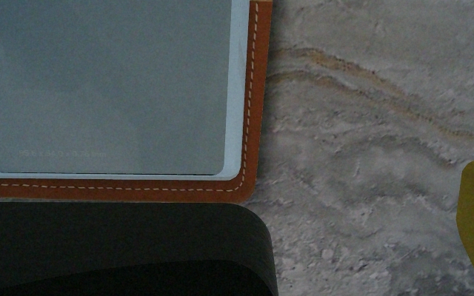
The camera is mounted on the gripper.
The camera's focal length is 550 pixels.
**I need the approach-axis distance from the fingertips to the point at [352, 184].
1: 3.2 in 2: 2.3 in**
2

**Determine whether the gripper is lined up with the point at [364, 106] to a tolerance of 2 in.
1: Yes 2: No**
1

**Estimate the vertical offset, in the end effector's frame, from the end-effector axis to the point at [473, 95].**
Up by 0.3 in.

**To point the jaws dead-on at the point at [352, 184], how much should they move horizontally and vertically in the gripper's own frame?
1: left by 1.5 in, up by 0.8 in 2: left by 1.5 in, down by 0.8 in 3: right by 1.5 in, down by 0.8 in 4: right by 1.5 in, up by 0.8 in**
3

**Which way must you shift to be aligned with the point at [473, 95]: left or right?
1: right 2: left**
1

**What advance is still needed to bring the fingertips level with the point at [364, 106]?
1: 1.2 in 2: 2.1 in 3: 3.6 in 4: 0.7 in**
2

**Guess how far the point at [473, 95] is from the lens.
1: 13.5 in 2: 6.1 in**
2

